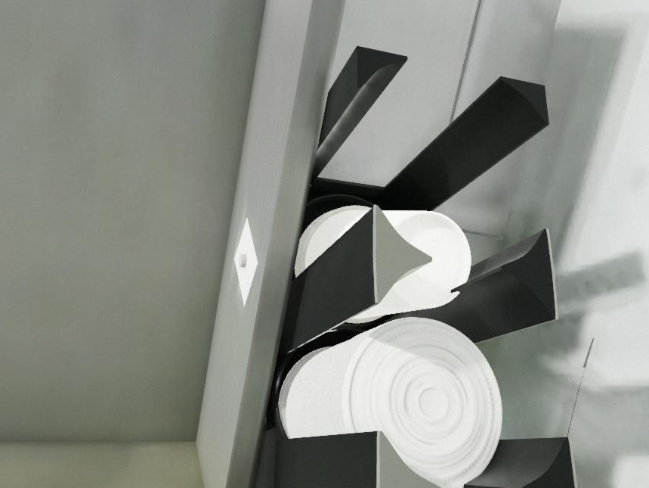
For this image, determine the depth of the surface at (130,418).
21.5 inches

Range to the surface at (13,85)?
17.3 inches

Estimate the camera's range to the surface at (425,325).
14.2 inches

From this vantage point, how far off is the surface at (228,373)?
18.6 inches

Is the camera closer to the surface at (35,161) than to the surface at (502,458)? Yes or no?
no

